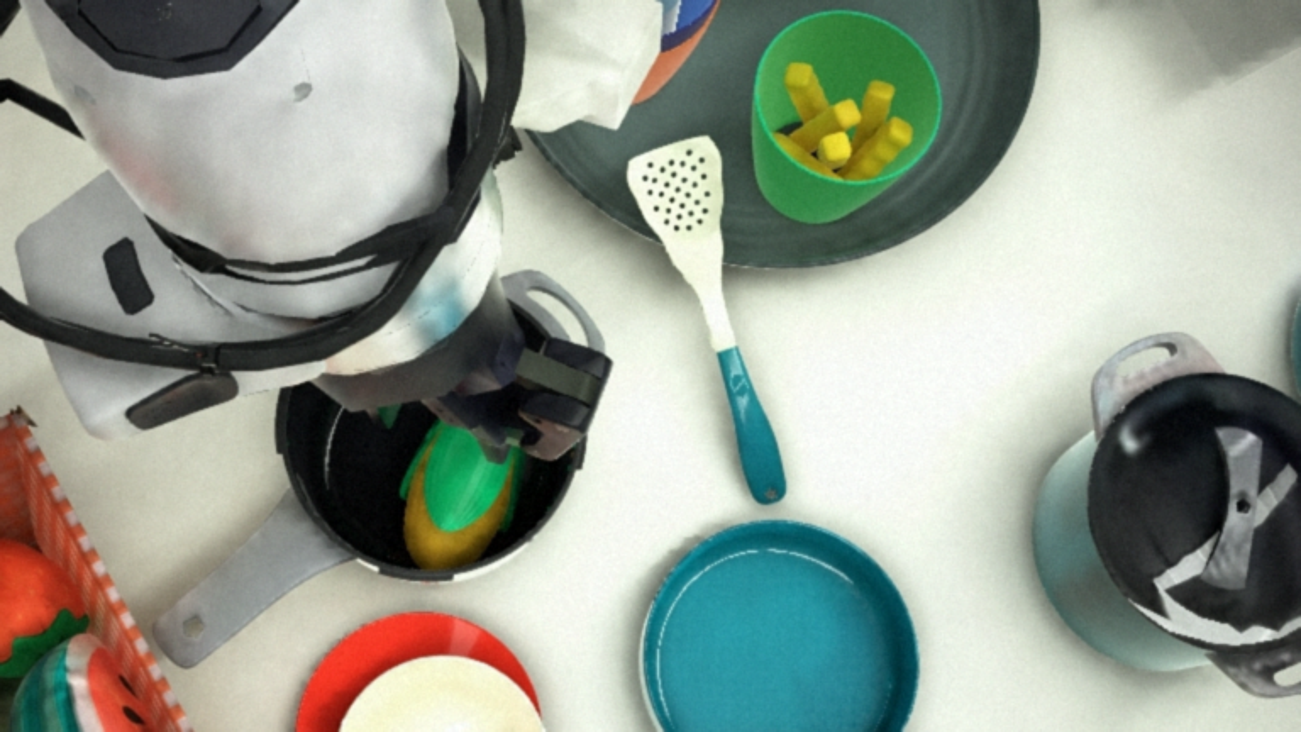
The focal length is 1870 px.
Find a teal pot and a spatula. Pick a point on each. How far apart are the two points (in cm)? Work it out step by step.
Teal pot: pixel (1103, 621), depth ≈ 75.7 cm
Spatula: pixel (747, 410), depth ≈ 78.6 cm
Gap in the image plane ≈ 16.6 cm
Depth gap = 78.6 - 75.7 = 2.9 cm
Total distance = √(gap in the image plane² + depth gap²) = √(16.6² + 2.9²) = 16.9 cm
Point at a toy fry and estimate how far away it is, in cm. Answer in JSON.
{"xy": [834, 121], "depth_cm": 78.6}
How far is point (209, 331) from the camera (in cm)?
48.6
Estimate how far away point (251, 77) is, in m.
0.37
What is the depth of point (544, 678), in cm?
76.7
